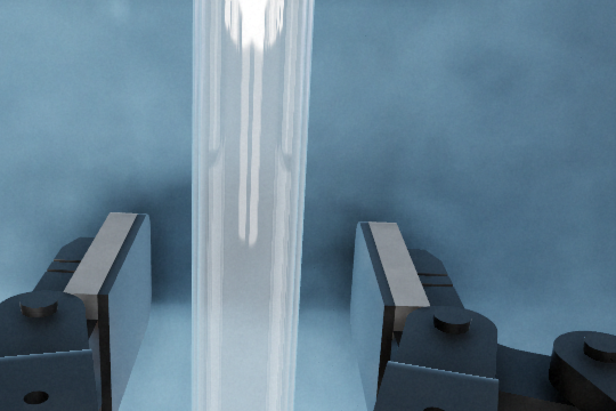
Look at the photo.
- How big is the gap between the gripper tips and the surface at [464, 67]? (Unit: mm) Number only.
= 53
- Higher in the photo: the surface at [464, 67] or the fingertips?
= the surface at [464, 67]
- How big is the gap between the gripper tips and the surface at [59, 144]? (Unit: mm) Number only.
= 43
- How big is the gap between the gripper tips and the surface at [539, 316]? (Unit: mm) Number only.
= 58
